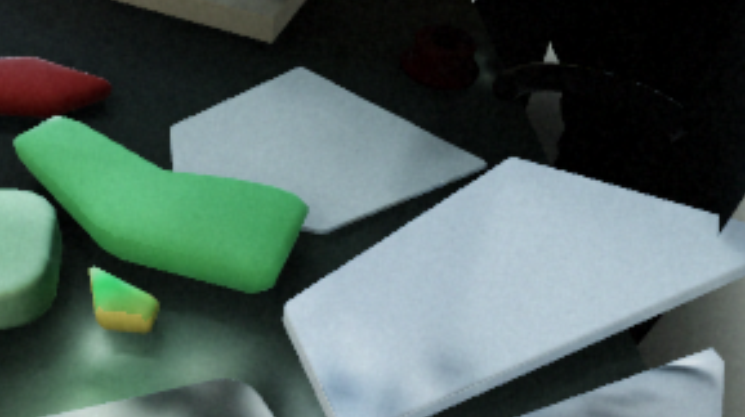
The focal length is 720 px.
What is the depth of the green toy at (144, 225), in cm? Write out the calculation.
Real size ≈ 2.9 cm
Edges: (133, 262), (163, 169)
Size in the image = √((163 - 133)² + (262 - 169)²) = 98 px
Distance = focal length · real size / size in the image = 720 · 2.9 / 98 = 21.3 cm
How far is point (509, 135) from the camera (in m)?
0.280
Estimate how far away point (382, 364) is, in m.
0.188
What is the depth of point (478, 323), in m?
0.201
